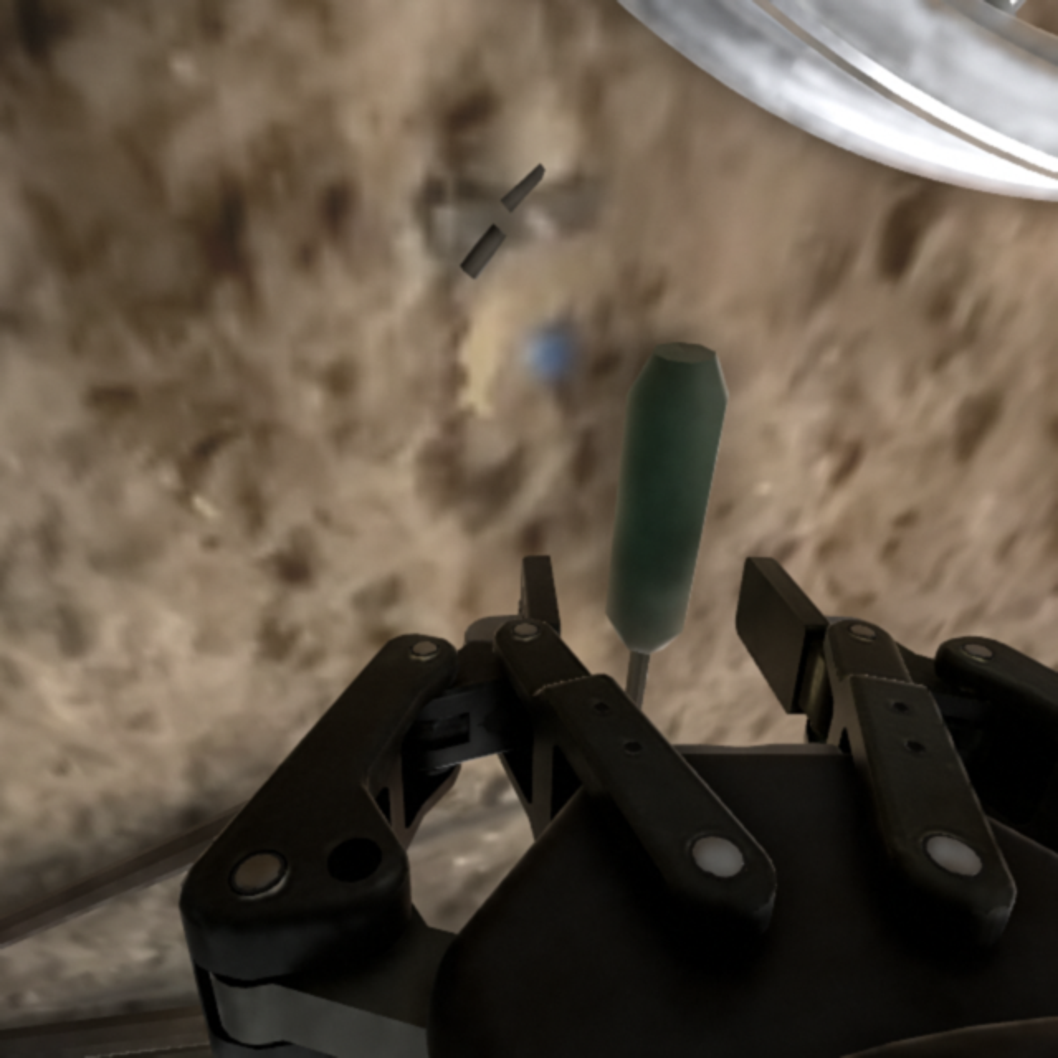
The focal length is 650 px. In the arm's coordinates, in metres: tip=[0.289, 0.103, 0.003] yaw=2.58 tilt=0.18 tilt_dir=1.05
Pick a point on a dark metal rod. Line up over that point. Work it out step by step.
Dark metal rod: pixel (144, 873)
Going straight down, the gripper lands at: (634, 559)
Error right in the image ≈ -0.178 m
Error up in the image ≈ -0.155 m
Image right, in the arm's axes = (cos(yaw), sin(yaw)) = (cos(2.58), sin(2.58)) = (-0.846, 0.533)
Image up, in the arm's axes = (-sin(yaw), cos(yaw)) = (-0.533, -0.846)
Move = error right × image right + error up × image up = -0.178 × (-0.846, 0.533) + (-0.155) × (-0.533, -0.846) = (0.233, 0.036) m
Goal = tip + move = (0.289, 0.103) + (0.233, 0.036) = (0.522, 0.139) m
Distance to move = √(0.233² + 0.036²) = 0.236 m
Lined up to begin with (within 0.02 m)? 0.236 ≥ 0.02, so no
